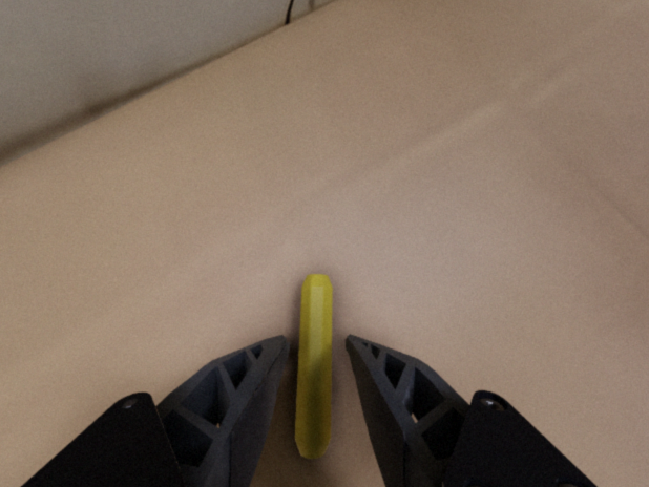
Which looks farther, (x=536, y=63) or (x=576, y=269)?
(x=536, y=63)

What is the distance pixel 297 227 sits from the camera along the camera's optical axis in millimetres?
151

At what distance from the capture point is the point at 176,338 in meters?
0.13

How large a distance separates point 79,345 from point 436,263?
21.1 centimetres

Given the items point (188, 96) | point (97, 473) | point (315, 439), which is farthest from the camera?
point (188, 96)

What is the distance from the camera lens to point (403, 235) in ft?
0.50

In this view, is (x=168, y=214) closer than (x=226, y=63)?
Yes

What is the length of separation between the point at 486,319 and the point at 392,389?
0.354ft

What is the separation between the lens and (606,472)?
12.1 centimetres

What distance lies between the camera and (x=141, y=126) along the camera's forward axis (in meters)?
0.17

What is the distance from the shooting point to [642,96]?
18.8 cm

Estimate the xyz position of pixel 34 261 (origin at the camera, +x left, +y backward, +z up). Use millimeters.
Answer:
(171, -141, -11)

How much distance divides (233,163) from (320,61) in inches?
4.45

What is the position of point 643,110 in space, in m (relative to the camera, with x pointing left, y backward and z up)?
(-0.264, -0.184, 0.110)

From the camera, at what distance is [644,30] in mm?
209

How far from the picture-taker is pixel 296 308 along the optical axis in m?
0.14

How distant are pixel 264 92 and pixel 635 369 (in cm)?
30.2
